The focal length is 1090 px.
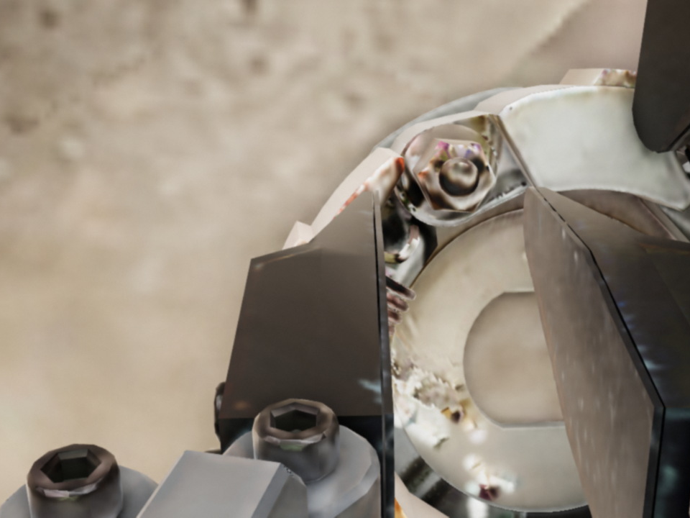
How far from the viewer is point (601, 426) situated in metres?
0.090

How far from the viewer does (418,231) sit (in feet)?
0.545

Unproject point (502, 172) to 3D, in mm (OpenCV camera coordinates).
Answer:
(24, -13, 165)

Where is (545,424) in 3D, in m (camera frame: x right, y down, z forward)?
(0.035, 0.029, 0.192)

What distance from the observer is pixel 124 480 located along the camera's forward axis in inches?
2.59

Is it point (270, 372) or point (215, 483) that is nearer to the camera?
point (215, 483)

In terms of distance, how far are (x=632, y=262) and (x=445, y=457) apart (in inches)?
4.05

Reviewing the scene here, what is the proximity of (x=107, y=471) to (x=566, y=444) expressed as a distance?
0.142m

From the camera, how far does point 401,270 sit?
0.560 ft

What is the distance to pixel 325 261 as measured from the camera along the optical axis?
9.6 centimetres

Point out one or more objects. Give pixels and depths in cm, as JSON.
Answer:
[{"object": "clutch nut", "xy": [438, 180], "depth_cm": 15.6}]

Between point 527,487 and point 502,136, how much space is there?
6.6cm

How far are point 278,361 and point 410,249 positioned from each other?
83 mm

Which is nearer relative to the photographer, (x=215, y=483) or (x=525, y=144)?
(x=215, y=483)

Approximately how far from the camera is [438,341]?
0.187m

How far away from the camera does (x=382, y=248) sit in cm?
10.0

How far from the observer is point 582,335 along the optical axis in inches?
3.84

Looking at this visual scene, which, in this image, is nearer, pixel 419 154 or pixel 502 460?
pixel 419 154
